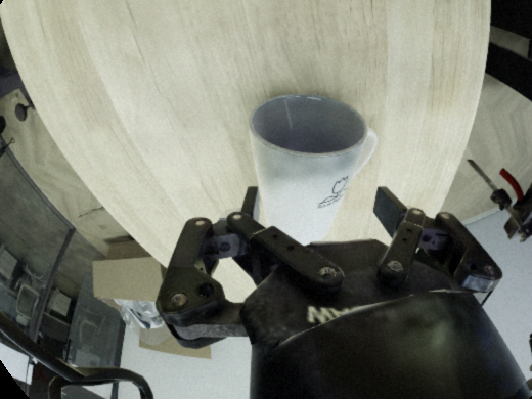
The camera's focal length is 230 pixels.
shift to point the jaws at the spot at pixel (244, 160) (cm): 6.3 left; 0.4 up
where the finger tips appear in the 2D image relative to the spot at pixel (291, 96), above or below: below
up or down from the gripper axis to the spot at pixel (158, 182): down
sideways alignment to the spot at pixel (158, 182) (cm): 16.8 left
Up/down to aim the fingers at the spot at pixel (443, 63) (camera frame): up
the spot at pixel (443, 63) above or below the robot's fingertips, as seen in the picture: above
